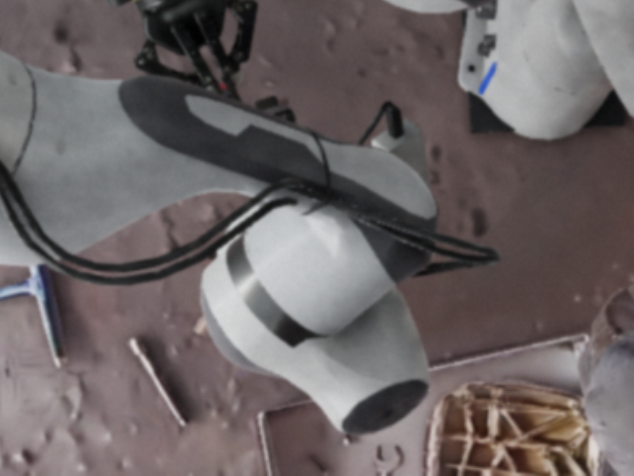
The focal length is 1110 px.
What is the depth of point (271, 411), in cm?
109.5
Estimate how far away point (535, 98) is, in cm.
112.8
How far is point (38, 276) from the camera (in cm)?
113.6
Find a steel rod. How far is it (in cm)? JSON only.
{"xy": [168, 398], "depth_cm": 113.4}
